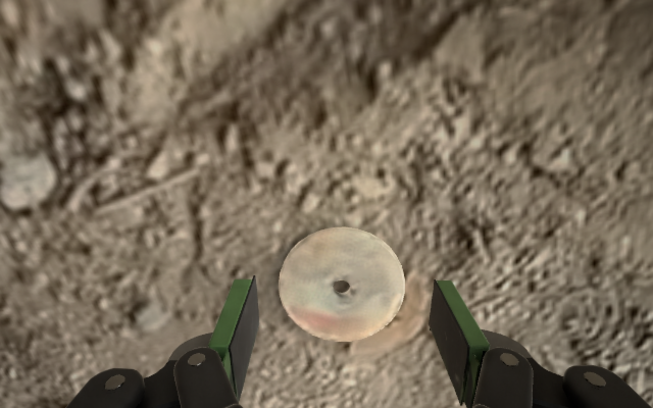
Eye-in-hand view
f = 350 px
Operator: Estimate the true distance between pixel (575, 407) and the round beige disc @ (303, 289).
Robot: Around 101mm
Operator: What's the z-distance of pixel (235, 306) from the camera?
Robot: Around 118mm
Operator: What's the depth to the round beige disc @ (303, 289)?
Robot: Around 157mm
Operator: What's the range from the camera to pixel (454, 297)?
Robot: Around 123mm
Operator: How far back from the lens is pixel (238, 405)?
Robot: Around 77mm
